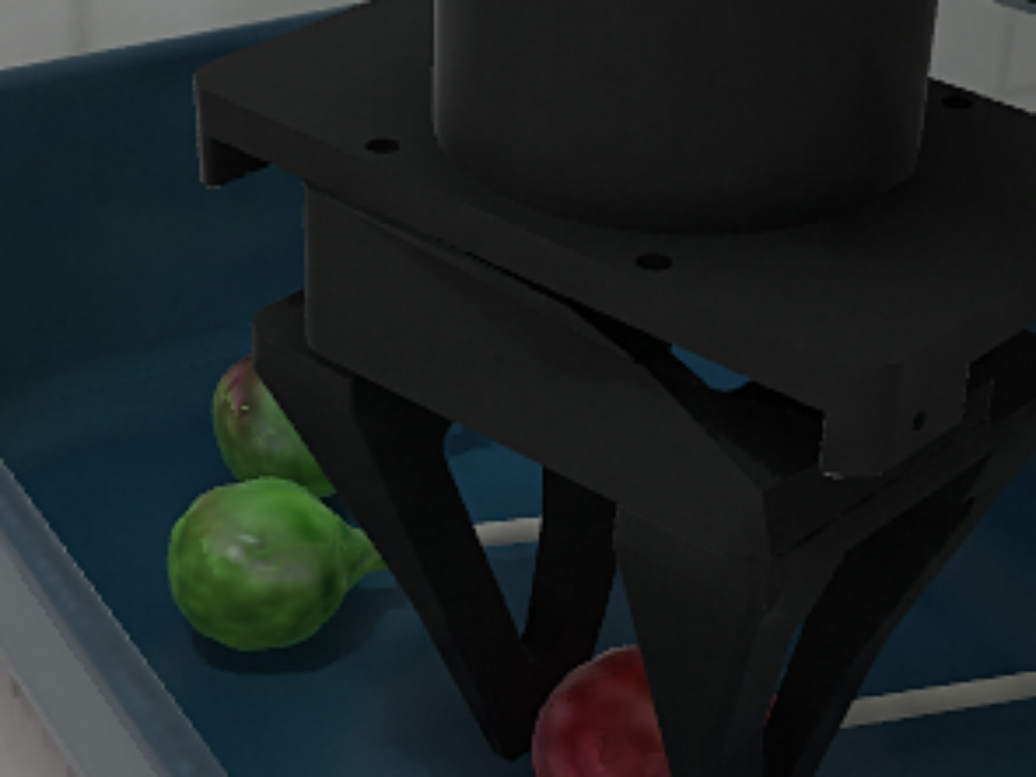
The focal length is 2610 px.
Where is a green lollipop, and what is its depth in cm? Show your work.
Position in the image: (246, 593)
Opposite edges: (191, 622), (325, 505)
Apparent size = sqrt((325 - 191)**2 + (622 - 505)**2) = 178 px
Real size ~ 2.6 cm
Depth = focal length * real size / apparent size = 2610 * 2.6 / 178 = 38.1 cm
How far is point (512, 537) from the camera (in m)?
0.41
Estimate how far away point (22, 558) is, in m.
0.31
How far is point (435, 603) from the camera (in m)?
0.34
